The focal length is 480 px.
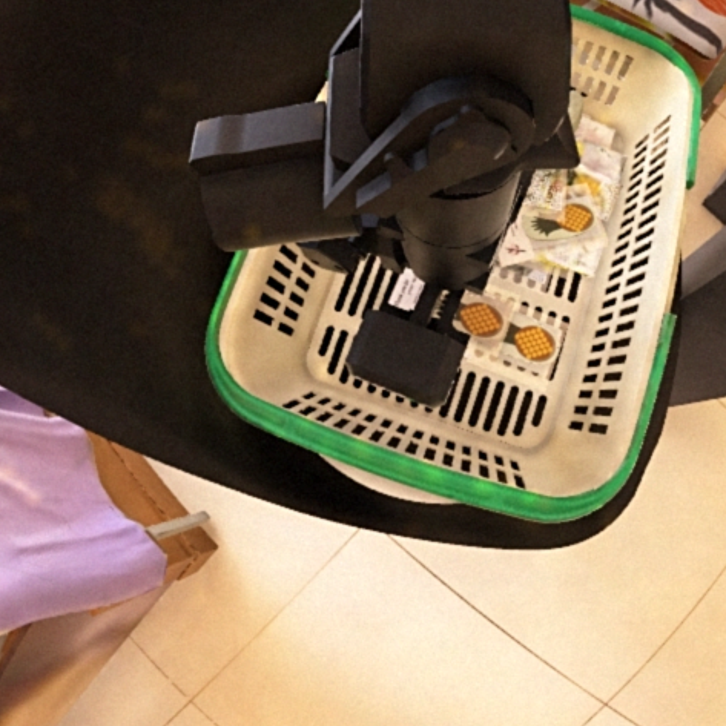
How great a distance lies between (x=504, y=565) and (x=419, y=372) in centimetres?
64.6

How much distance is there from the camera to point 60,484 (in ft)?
1.89

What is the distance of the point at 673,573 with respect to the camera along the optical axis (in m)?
0.69

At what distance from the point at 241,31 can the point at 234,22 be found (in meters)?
0.01

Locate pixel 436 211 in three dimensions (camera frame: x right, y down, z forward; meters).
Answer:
(0.027, -0.058, 0.176)

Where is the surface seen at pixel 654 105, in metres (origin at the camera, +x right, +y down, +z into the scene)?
(0.259, -0.240, 0.337)

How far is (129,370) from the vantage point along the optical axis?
289 millimetres

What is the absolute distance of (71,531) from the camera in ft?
1.69

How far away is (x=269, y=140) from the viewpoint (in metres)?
0.16

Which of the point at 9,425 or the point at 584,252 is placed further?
the point at 9,425

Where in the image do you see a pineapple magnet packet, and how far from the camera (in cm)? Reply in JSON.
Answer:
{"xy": [528, 339], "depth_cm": 39.2}

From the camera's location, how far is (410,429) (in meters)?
0.37

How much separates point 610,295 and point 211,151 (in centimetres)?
32.2

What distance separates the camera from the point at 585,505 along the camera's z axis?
0.875 ft

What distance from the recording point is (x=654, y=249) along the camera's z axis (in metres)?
0.29

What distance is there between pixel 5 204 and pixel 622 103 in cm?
51.9

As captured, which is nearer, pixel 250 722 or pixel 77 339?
pixel 77 339
